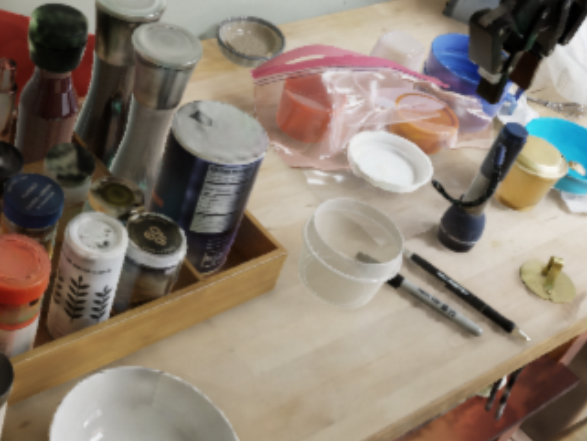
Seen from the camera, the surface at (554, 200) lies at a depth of 120 cm.
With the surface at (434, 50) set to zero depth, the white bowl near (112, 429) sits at -48 cm.
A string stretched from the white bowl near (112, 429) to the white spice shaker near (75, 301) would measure 10 cm.
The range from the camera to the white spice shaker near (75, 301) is 78 cm.
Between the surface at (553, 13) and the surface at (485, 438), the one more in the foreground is the surface at (553, 13).
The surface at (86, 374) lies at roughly 82 cm from the camera.
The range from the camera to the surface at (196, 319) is 89 cm.
